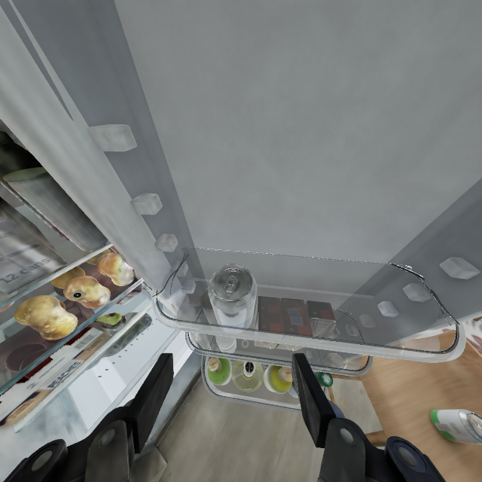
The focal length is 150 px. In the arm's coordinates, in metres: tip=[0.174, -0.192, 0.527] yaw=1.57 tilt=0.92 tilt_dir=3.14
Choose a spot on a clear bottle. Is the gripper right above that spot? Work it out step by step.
Clear bottle: at (251, 371)
Where the gripper would land: (238, 382)
Offset right in the picture ~ 0.032 m
Offset up in the picture ~ 0.012 m
Picture right, in the arm's axes = (cos(yaw), sin(yaw)) = (cos(1.57), sin(1.57)) = (0.001, 1.000)
Picture up, in the arm's axes = (-sin(yaw), cos(yaw)) = (-1.000, 0.001)
Move = offset right * picture right + offset up * picture up = 0.032 * (0.001, 1.000) + 0.012 * (-1.000, 0.001) = (-0.012, 0.032) m
Target = tip + move = (0.174, -0.192) + (-0.012, 0.032) = (0.162, -0.160) m
Distance to move = sqrt((-0.012)**2 + 0.032**2) = 0.034 m
Lined up (within 0.02 m)? 0.034 >= 0.02, so no
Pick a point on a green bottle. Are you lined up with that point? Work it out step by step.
Green bottle: at (218, 373)
Where the gripper would land: (238, 382)
Offset right in the picture ~ -0.055 m
Offset up in the picture ~ 0.015 m
Picture right, in the arm's axes = (cos(yaw), sin(yaw)) = (cos(1.57), sin(1.57)) = (0.001, 1.000)
Picture up, in the arm's axes = (-sin(yaw), cos(yaw)) = (-1.000, 0.001)
Move = offset right * picture right + offset up * picture up = -0.055 * (0.001, 1.000) + 0.015 * (-1.000, 0.001) = (-0.015, -0.055) m
Target = tip + move = (0.174, -0.192) + (-0.015, -0.055) = (0.159, -0.247) m
Distance to move = sqrt((-0.015)**2 + (-0.055)**2) = 0.057 m
Lined up (within 0.02 m)? 0.057 >= 0.02, so no
